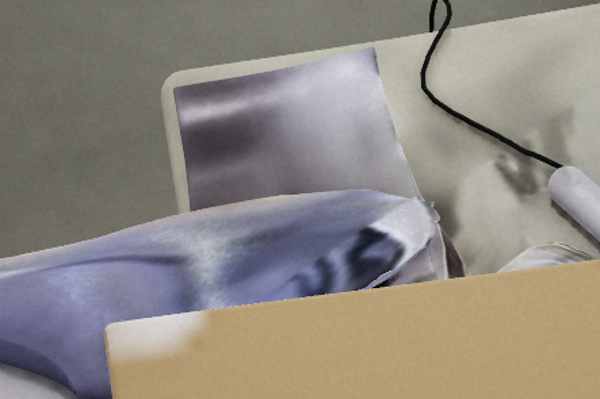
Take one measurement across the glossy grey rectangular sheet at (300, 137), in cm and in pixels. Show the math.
Physical span ≈ 17.4 cm
Opposite edges: (184, 154), (394, 124)
Span in pixels = √((394 - 184)² + (154 - 124)²) = 212 px
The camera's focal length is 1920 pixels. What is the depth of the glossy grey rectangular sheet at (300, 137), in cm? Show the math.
Depth = focal length · physical span / span in pixels = 1920 · 17.4 / 212 = 157.6 cm
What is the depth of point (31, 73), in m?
2.168
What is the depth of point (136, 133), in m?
2.112
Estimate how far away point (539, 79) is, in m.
1.588
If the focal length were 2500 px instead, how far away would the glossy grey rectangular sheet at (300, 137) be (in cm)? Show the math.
Depth = focal length · physical span / span in pixels = 2500 · 17.4 / 212 = 205.2 cm
